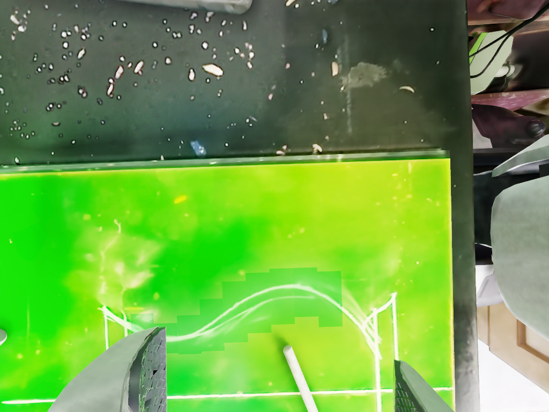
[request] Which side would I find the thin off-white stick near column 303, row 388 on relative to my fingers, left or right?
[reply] right
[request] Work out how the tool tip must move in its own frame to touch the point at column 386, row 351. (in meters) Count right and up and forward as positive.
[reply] +0.071, -0.021, +0.036
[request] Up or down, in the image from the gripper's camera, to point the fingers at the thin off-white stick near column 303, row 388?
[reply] down
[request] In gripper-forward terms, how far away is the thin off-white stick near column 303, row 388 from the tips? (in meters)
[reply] 0.031
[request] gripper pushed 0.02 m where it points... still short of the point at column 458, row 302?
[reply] yes
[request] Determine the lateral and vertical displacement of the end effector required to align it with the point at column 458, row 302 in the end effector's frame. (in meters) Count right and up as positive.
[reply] +0.123, +0.007
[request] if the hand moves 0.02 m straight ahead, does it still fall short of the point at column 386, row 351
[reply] yes
